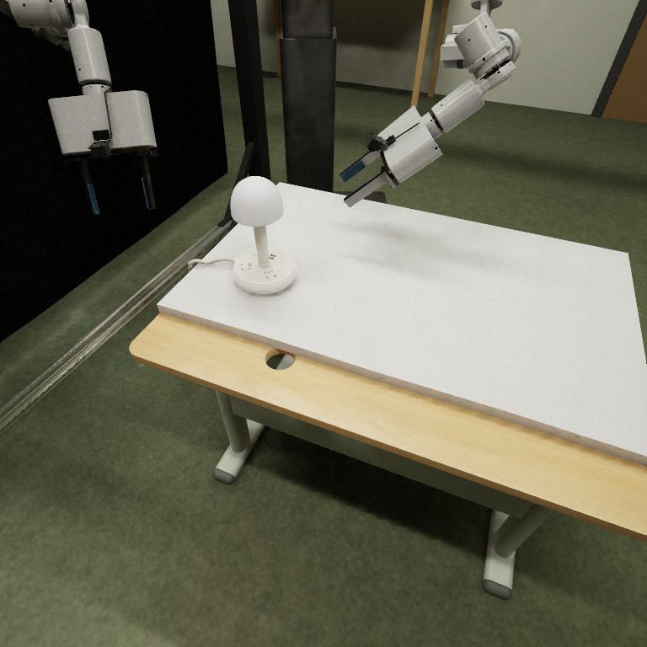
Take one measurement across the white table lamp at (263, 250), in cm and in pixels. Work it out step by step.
True size ≈ 20.2 cm
Endpoints: (259, 176), (266, 293)
Apparent size = √((266 - 259)² + (293 - 176)²) = 117 px
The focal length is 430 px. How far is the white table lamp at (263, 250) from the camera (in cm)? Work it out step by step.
Depth = focal length × true size / apparent size = 430 × 20.2 / 117 = 74.2 cm
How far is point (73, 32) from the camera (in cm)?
70.3
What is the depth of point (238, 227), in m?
0.958
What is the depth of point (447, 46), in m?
0.935
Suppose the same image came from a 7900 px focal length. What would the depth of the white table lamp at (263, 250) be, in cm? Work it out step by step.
Depth = focal length × true size / apparent size = 7900 × 20.2 / 117 = 1363.9 cm
